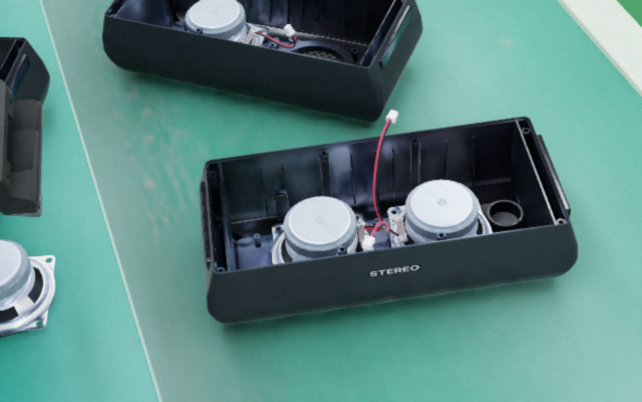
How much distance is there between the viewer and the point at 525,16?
2.880 feet

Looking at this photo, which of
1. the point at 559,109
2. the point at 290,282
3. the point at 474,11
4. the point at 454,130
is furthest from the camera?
the point at 474,11

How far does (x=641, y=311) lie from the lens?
0.669m

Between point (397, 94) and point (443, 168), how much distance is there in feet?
0.378

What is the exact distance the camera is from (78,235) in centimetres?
74.3

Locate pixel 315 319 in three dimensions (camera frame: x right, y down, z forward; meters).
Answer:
(-0.004, 0.075, 0.682)

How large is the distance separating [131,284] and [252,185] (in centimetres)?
10.4

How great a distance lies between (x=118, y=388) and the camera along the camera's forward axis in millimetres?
654

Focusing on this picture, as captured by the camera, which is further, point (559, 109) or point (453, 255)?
point (559, 109)

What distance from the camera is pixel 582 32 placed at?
85.9 centimetres

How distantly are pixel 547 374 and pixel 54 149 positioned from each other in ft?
1.312

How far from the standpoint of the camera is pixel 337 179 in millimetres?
721

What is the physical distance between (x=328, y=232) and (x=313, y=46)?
0.765ft

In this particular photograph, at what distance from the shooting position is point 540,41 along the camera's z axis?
2.804ft

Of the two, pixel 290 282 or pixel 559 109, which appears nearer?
pixel 290 282

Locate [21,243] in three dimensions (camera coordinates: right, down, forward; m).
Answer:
(-0.208, 0.030, 0.741)

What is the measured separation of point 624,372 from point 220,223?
0.280 metres

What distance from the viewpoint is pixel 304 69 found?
2.522ft

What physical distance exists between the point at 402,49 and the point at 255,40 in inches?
5.06

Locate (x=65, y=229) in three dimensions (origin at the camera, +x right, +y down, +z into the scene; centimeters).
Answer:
(-17.9, 2.0, 74.8)

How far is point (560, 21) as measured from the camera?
2.855 ft

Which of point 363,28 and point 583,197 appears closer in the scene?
point 583,197

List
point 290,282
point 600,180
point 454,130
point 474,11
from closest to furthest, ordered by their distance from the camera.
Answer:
point 290,282 < point 454,130 < point 600,180 < point 474,11
